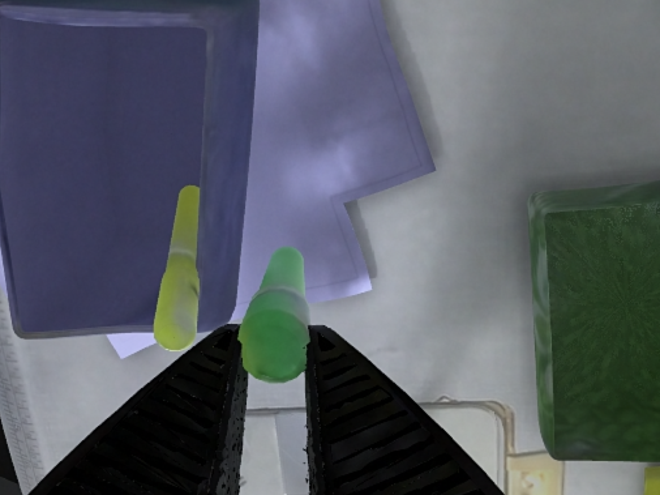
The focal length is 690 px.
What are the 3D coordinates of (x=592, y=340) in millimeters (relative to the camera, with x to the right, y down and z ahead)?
(131, 47, 352)

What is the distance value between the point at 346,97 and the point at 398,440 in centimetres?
23.7

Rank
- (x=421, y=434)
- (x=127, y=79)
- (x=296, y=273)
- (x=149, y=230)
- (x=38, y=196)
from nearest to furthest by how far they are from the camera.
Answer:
1. (x=421, y=434)
2. (x=296, y=273)
3. (x=38, y=196)
4. (x=127, y=79)
5. (x=149, y=230)

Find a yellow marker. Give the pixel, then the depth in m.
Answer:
(180, 303), 0.209 m

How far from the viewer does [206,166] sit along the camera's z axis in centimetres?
23.3

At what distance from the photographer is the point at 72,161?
0.988 feet

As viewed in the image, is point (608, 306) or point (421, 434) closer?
point (421, 434)

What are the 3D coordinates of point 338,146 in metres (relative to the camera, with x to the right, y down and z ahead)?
(0.004, -0.046, 0.324)

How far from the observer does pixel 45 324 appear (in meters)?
0.288

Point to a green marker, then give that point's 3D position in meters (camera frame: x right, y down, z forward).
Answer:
(281, 311), at (-0.008, 0.011, 0.118)

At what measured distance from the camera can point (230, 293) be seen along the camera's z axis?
0.277 m

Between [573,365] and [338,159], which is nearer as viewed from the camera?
[338,159]

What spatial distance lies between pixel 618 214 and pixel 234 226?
0.184m

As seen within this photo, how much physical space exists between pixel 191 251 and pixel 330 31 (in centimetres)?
12.2

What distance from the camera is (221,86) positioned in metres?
0.231

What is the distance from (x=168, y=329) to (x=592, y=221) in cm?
21.9

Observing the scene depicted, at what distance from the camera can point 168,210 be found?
0.334 m

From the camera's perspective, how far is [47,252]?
290 millimetres

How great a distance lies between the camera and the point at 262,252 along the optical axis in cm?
34.2
